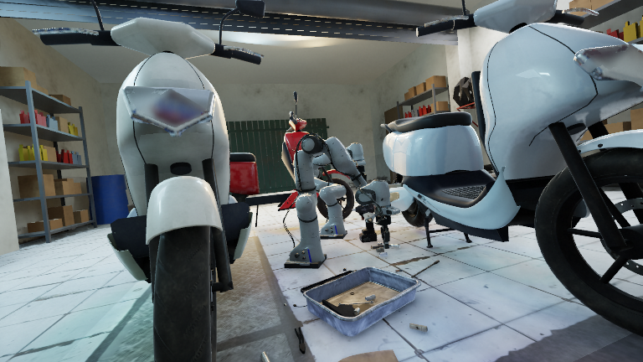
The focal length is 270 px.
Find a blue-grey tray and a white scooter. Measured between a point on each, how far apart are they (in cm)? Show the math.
Blue-grey tray: at (398, 286), depth ≈ 108.6 cm
White scooter: at (570, 91), depth ≈ 71.7 cm
Difference in the image plane ≈ 75.6 cm
Depth difference = 108.6 − 71.7 = 36.9 cm
Distance = √(difference in the image plane² + depth difference²) = √(75.6² + 36.9²) = 84.1 cm
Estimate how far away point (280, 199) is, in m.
2.522
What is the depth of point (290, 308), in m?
1.039
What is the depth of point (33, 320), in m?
1.169
